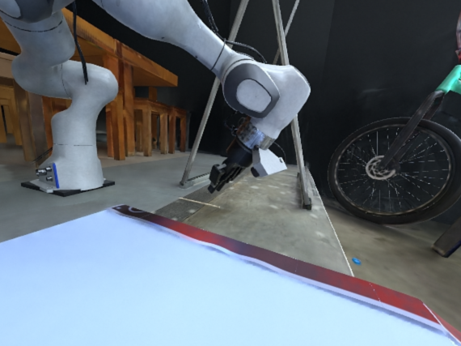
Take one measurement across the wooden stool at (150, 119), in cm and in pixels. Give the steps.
Physical size ≈ 44.4 cm
Edge pixels: (150, 98), (150, 156)
Size in pixels = 156 - 98 = 58 px
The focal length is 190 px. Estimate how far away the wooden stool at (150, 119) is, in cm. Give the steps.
Distance = focal length × physical size / size in pixels = 190 × 44.4 / 58 = 145.4 cm
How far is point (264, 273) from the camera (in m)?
0.301
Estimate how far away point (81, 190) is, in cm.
60.1
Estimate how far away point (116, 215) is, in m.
0.462
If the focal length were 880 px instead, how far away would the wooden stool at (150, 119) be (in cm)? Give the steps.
Distance = focal length × physical size / size in pixels = 880 × 44.4 / 58 = 673.7 cm
